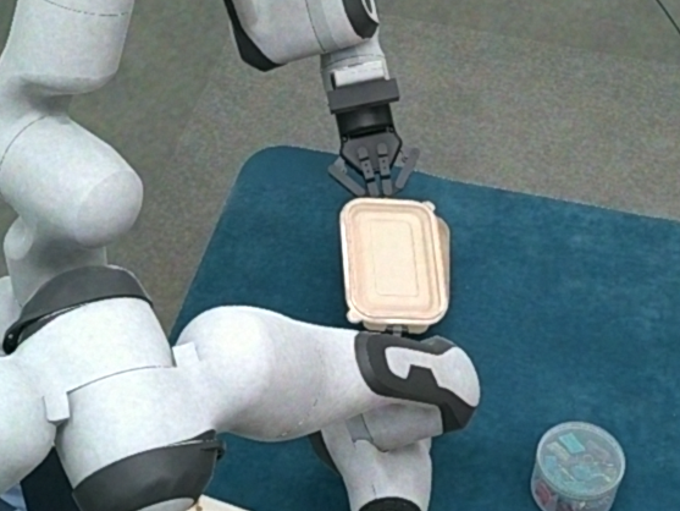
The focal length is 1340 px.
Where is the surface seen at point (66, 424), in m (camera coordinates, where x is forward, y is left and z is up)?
(1.028, 0.208, -0.129)

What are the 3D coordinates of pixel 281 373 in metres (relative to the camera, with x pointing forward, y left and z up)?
(1.088, 0.047, -0.096)

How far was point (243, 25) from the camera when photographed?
165.7cm

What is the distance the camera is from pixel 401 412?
135.1cm

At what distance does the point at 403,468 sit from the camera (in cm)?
139.4

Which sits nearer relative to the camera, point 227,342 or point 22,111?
point 227,342

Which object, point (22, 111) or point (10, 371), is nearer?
point (10, 371)

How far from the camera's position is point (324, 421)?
118.4cm

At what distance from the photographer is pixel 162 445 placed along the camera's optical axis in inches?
40.13

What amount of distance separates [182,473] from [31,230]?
48.5 centimetres

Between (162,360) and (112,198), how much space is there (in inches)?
13.60

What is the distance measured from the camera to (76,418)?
3.355ft

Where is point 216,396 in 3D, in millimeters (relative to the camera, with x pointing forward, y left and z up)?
(1068, 98, -112)

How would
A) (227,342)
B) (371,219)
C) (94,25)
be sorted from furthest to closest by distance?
(371,219)
(94,25)
(227,342)

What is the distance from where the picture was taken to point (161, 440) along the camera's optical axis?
1020mm

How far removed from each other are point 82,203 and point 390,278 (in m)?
0.464

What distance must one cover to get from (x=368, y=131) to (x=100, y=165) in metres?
0.485

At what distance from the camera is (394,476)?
1381 mm

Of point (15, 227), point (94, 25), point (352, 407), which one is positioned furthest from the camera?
point (15, 227)

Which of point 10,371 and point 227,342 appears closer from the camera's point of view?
point 10,371

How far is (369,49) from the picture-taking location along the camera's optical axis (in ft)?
5.749

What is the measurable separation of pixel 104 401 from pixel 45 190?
0.402 m

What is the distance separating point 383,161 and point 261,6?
257mm
